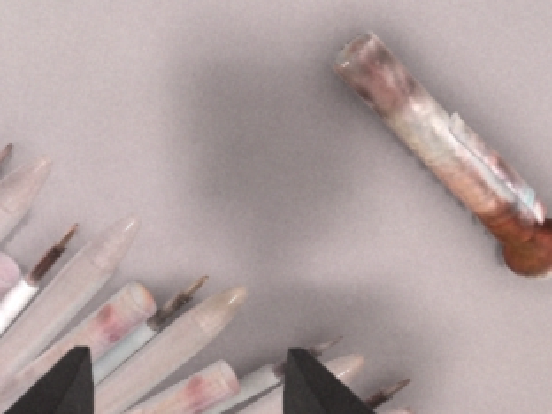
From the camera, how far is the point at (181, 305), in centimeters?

16.5 cm

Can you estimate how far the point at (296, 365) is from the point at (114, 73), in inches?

3.1 in

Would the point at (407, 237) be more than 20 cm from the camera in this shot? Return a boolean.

false

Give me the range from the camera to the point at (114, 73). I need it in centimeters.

13.8 cm

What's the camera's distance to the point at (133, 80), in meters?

0.140 m

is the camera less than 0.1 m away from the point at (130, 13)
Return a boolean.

false

